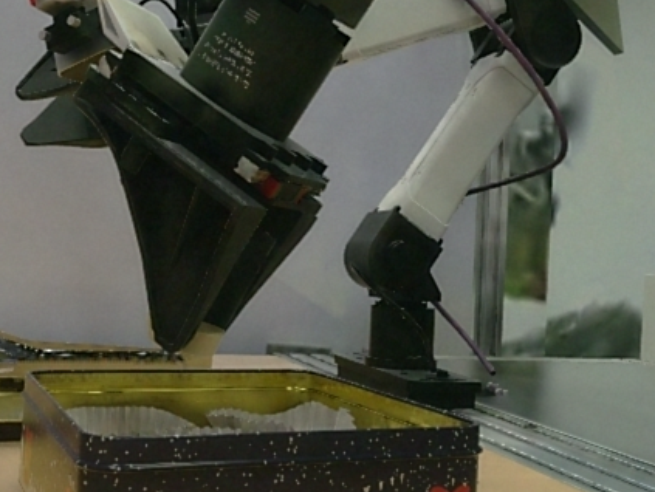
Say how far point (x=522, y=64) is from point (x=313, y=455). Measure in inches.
23.2
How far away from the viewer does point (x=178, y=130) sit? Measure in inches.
14.0
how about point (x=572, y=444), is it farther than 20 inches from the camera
Yes.
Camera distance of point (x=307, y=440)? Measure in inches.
12.5
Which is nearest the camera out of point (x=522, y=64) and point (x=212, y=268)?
point (x=212, y=268)
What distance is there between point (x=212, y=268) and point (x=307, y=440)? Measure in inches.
3.1
